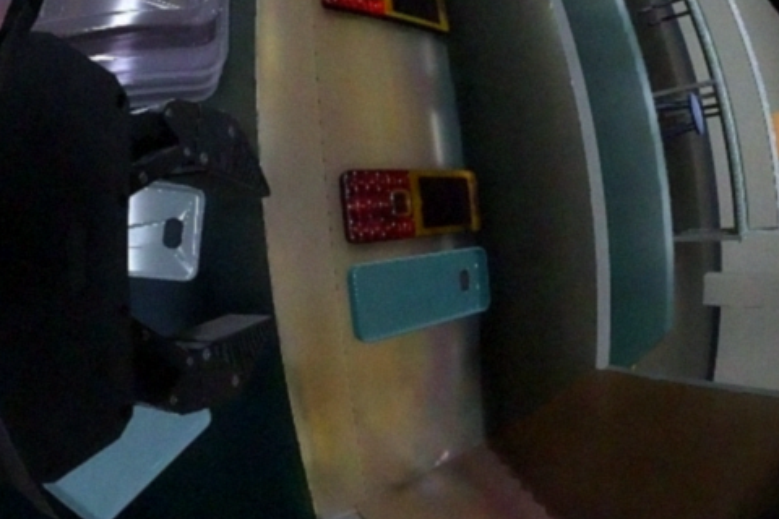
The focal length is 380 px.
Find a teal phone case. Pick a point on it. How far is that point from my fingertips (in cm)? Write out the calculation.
Where the fingertips would meet: pixel (252, 256), depth ≈ 20.4 cm
Teal phone case: pixel (380, 308), depth ≈ 29.3 cm
Forward = object depth − fingertip depth = 29.3 − 20.4 = 8.9 cm
Right of the fingertips ≈ 7.2 cm
Down from the fingertips ≈ 4.1 cm
Total distance = √(forward² + right² + down²) = √(8.9² + 7.2² + 4.1²) = 12.2 cm
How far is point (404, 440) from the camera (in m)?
0.307
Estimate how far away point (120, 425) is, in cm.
6.2
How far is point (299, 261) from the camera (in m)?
0.261
